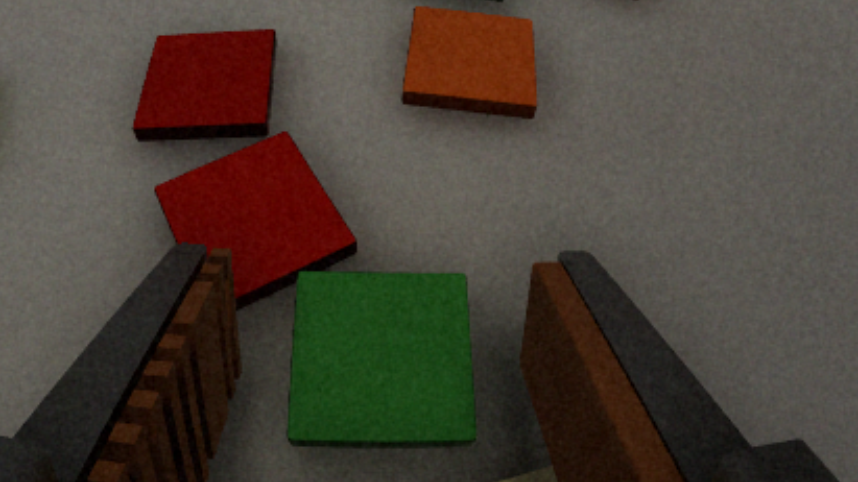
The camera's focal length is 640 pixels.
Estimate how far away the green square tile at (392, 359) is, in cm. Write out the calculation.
True size ≈ 2.5 cm
Opposite edges: (290, 359), (471, 359)
Size in the image = 471 − 290 = 181 px
Depth = focal length × true size / size in the image = 640 × 2.5 / 181 = 8.8 cm
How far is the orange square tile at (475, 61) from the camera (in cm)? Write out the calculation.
True size ≈ 2.5 cm
Opposite edges: (407, 54), (536, 69)
Size in the image = √((536 − 407)² + (69 − 54)²) = 130 px
Depth = focal length × true size / size in the image = 640 × 2.5 / 130 = 12.3 cm
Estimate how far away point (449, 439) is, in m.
0.078
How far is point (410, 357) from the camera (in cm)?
8.5
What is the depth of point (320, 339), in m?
0.086
